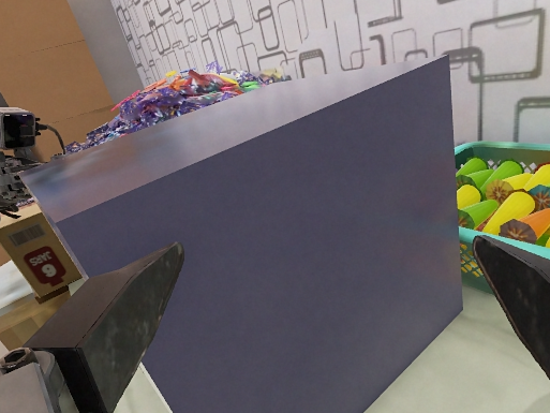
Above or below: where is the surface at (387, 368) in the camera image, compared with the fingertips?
Below.
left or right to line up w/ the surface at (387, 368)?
right
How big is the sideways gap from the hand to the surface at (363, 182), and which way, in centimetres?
3 to the right
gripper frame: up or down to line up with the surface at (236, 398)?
down
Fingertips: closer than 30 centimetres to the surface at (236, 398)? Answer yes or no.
Yes.
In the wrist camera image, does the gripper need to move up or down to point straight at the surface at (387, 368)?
down
